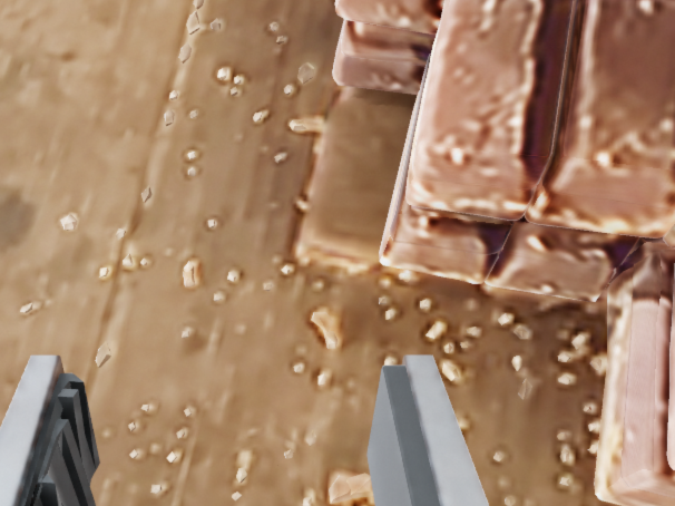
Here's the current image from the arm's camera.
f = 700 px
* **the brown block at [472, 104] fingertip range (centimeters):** 10
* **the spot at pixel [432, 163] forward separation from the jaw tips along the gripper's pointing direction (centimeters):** 8
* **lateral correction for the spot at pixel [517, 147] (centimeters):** right: 6
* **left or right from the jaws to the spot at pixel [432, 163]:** right
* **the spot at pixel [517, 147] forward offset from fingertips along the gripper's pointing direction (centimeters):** 7
